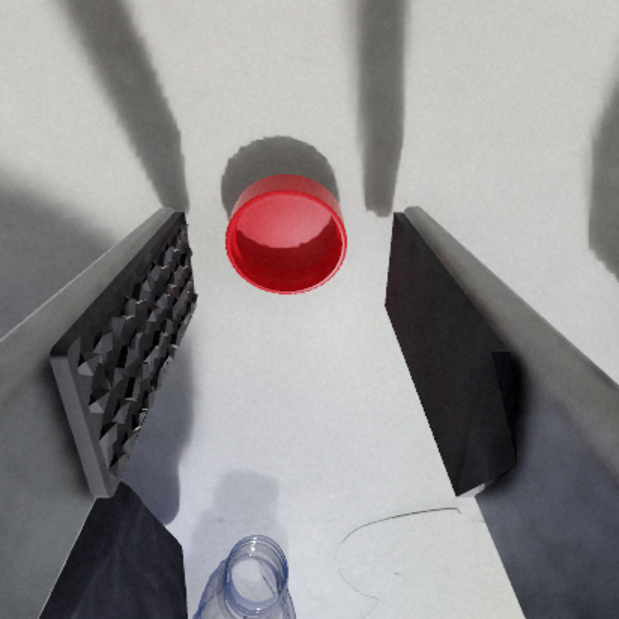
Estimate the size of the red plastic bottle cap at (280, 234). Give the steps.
Real size ≈ 2.9 cm
Endpoints: (225, 234), (347, 234)
Apparent size = 347 - 225 = 122 px
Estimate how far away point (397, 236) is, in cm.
8.3
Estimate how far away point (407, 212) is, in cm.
8.5
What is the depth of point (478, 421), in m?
0.046
